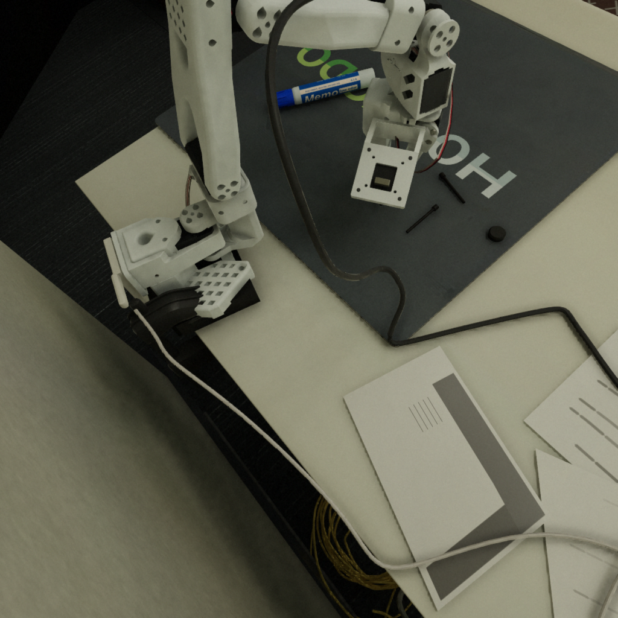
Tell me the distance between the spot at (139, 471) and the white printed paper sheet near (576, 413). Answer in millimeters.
375 mm
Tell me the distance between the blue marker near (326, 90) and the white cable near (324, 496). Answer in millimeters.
435 mm
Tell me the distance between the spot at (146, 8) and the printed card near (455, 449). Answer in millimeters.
2203 mm
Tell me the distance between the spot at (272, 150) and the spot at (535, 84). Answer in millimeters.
297 mm
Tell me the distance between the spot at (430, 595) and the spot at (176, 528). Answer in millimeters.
217 mm
